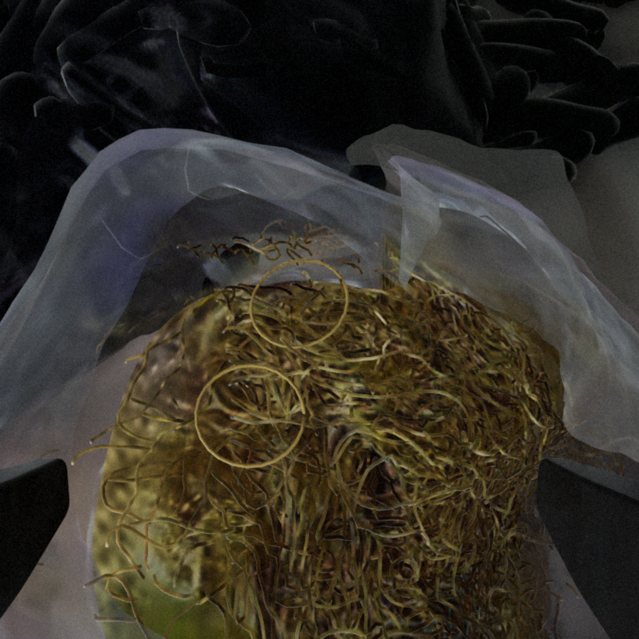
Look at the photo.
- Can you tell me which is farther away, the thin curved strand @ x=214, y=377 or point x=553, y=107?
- That's point x=553, y=107.
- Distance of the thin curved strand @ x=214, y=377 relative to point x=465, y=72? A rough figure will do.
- Roughly 7in in a straight line.
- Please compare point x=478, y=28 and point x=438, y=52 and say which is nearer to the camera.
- That's point x=438, y=52.
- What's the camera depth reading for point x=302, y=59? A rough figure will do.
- 6in or so.
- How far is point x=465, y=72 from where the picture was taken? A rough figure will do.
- Close to 8in.
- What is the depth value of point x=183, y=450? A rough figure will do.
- It's 5in away.
